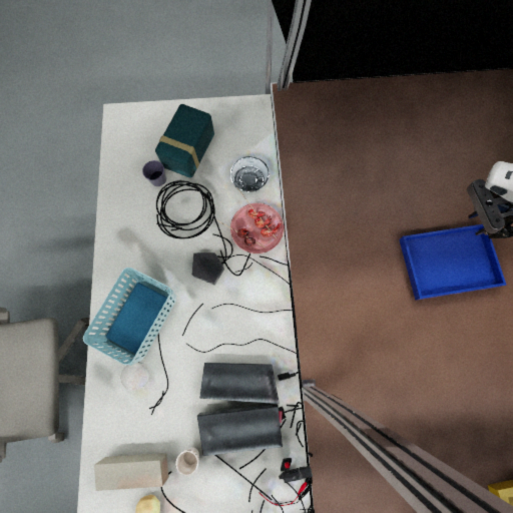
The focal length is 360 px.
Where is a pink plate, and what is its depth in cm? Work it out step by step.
Pixel: (270, 243)
Endpoints: (230, 228), (283, 228)
Apparent span = 283 − 230 = 53 px
True span ≈ 19.3 cm
Distance from the camera = focal length × true span ÷ apparent span = 360 × 19.3 ÷ 53 = 131.1 cm
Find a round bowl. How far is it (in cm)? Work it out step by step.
Pixel: (249, 180)
Endpoints: (235, 188), (262, 161)
Apparent span = √((262 − 235)² + (188 − 161)²) = 38 px
True span ≈ 14.9 cm
Distance from the camera = focal length × true span ÷ apparent span = 360 × 14.9 ÷ 38 = 141.2 cm
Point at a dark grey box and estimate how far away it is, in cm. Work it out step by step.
Pixel: (251, 427)
Endpoints: (199, 434), (280, 425)
Apparent span = √((280 − 199)² + (434 − 425)²) = 81 px
True span ≈ 25.0 cm
Distance from the camera = focal length × true span ÷ apparent span = 360 × 25.0 ÷ 81 = 111.1 cm
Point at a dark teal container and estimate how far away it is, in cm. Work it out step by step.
Pixel: (184, 136)
Endpoints: (170, 170), (200, 110)
Apparent span = √((200 − 170)² + (170 − 110)²) = 67 px
True span ≈ 24.3 cm
Distance from the camera = focal length × true span ÷ apparent span = 360 × 24.3 ÷ 67 = 130.6 cm
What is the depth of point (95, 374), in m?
1.199
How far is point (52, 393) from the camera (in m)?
1.406
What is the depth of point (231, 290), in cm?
126.8
